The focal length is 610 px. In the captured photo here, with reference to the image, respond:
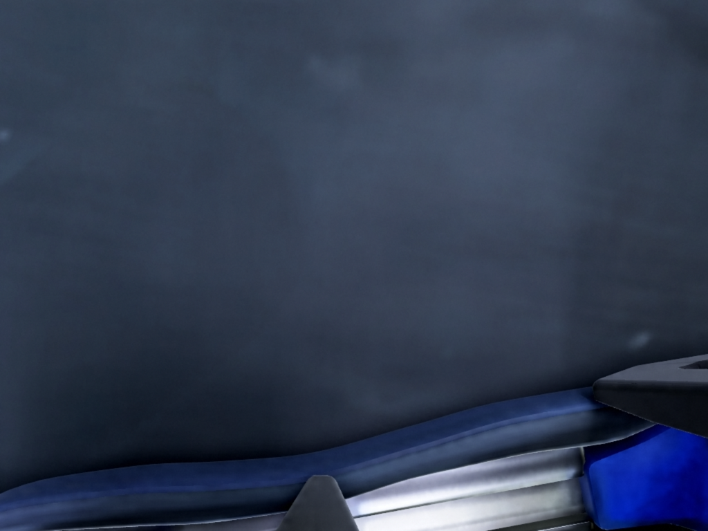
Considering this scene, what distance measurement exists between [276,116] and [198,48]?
0.068ft

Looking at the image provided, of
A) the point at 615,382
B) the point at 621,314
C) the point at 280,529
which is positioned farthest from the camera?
the point at 621,314

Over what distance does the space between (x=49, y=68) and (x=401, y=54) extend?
0.234 feet

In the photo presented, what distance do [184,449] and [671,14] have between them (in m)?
0.135

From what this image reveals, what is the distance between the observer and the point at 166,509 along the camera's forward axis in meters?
0.108

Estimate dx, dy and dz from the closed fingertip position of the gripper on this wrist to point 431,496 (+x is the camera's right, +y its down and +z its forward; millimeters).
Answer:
(20, 0, 3)

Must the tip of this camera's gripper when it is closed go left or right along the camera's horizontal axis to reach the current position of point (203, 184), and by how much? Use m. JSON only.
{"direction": "left", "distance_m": 0.025}

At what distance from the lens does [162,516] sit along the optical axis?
0.355ft

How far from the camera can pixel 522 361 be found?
0.126 meters

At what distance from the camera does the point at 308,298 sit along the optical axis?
0.124 metres

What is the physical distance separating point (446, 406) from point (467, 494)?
18 mm

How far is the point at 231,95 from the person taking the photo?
123mm

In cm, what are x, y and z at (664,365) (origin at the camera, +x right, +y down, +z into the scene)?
(5.7, 1.8, 11.1)

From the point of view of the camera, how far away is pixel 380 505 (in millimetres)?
113

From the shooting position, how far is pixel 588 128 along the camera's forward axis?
0.126 metres

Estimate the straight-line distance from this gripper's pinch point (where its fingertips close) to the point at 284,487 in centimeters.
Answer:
0.7

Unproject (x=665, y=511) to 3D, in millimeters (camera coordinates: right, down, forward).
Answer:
(58, 46, 113)

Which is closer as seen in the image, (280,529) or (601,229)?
(280,529)

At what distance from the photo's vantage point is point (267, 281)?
0.407 feet

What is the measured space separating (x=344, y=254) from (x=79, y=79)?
6.4cm

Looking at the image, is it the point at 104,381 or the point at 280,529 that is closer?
the point at 280,529

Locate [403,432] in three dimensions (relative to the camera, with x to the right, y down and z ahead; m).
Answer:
(0.010, 0.032, 0.118)

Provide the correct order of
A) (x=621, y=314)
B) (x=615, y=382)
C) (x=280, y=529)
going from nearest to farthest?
(x=280, y=529)
(x=615, y=382)
(x=621, y=314)

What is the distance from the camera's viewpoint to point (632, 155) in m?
0.126

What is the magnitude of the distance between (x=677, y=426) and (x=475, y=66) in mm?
77
